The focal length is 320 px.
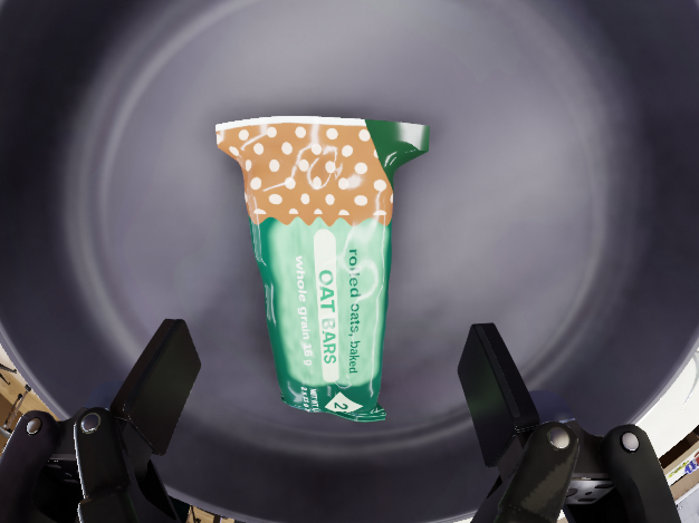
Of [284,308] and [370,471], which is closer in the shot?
[284,308]

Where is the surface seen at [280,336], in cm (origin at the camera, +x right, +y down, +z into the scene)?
(-2.3, 2.5, 10.4)

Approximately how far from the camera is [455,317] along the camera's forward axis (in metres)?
0.130

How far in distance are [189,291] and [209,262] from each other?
19 mm

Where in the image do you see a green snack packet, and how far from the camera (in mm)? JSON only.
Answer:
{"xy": [337, 257], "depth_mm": 90}

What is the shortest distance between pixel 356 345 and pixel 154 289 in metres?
0.092

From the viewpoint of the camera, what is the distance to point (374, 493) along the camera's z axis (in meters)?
0.155

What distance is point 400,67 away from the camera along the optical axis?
0.280ft

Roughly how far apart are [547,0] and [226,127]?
0.106m

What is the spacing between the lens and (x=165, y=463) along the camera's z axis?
126mm

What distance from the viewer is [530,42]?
0.078m

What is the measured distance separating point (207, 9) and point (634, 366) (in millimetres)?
217

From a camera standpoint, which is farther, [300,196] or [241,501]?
[241,501]

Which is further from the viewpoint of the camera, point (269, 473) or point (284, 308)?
point (269, 473)

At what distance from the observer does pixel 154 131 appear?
0.303 ft

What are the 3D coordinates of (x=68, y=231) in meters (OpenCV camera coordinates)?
(-0.119, -0.013, 0.100)

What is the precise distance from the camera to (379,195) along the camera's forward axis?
0.082 meters

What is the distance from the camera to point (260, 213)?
0.277 ft
